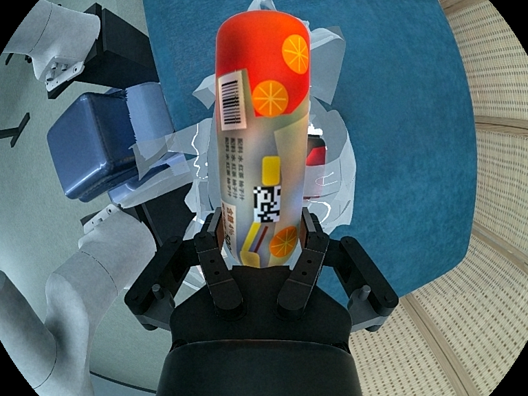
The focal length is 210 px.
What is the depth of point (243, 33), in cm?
8.5
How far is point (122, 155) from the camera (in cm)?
37.9
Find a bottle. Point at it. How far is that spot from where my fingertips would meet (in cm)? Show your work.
Where the fingertips would meet: pixel (261, 217), depth ≈ 17.0 cm
Bottle: pixel (263, 38), depth ≈ 8.6 cm
Ahead = object depth - fingertip depth = 8.6 - 17.0 = -8.4 cm
Right of the fingertips ≈ 0.2 cm
Down from the fingertips ≈ -9.9 cm
Distance = √(ahead² + right² + down²) = √((-8.4)² + 0.2² + (-9.9)²) = 13.0 cm
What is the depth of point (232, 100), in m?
0.10
